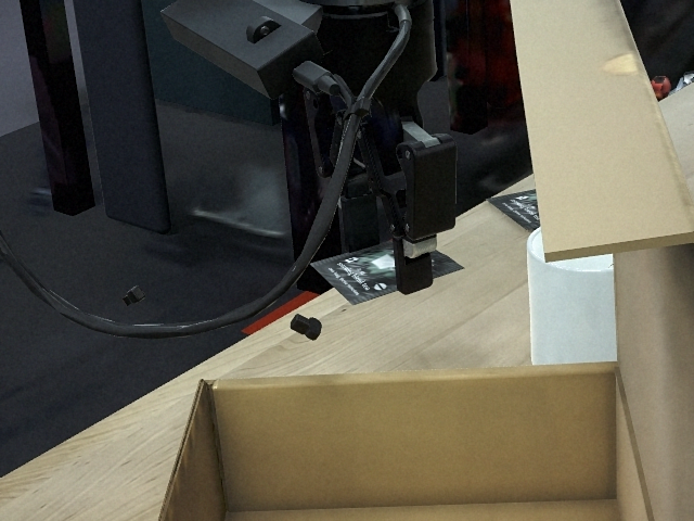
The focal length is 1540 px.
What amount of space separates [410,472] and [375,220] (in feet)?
0.69

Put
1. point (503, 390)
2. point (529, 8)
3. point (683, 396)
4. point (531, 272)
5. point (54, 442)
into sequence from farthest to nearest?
1. point (54, 442)
2. point (531, 272)
3. point (503, 390)
4. point (529, 8)
5. point (683, 396)

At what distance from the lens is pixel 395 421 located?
2.593ft

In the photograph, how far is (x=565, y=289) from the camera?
0.86 m

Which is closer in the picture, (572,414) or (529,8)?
(529,8)

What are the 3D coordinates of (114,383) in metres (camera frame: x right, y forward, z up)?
(-0.419, 2.784, -0.222)

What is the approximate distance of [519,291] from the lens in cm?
103.9

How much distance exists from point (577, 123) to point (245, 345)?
1.714ft

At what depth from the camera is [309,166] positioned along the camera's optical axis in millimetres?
2928

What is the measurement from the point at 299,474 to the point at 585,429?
0.15 meters

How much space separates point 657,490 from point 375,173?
311mm

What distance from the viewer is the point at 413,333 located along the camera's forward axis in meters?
0.99

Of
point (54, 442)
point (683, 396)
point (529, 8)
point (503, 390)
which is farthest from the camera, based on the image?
point (54, 442)

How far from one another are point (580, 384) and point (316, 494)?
15.1 centimetres

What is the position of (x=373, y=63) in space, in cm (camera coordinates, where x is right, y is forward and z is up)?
(1.5, 84.6, 10.8)

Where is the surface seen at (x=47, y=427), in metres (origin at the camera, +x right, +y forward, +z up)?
(-0.516, 2.661, -0.287)

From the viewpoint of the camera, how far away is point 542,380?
2.544ft

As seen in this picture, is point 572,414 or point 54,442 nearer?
point 572,414

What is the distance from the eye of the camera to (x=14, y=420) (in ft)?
8.83

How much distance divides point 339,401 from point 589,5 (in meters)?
0.26

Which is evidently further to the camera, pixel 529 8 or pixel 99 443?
pixel 99 443

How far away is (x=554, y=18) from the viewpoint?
24.23 inches

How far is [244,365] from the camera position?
3.195 feet
